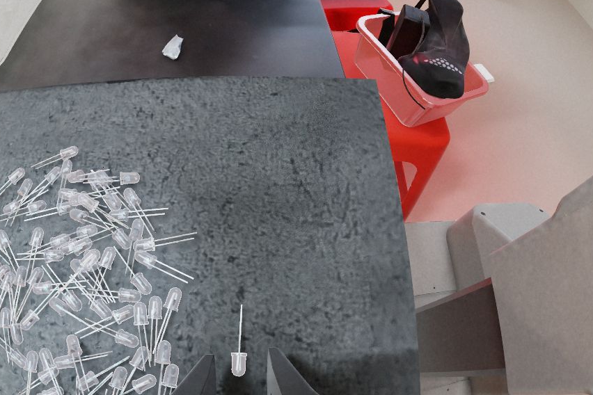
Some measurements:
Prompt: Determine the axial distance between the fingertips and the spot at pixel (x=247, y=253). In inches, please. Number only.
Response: 1.7

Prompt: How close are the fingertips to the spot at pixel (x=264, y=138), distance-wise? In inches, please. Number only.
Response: 3.9

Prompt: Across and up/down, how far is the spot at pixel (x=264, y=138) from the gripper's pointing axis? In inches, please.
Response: right: 0.4; up: 2.4

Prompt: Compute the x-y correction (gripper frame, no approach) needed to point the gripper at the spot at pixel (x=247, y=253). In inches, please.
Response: right: 0.1; up: 0.8

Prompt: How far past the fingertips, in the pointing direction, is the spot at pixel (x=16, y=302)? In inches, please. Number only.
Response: 0.9

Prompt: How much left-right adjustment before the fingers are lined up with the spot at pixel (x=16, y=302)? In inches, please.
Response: left: 3.8

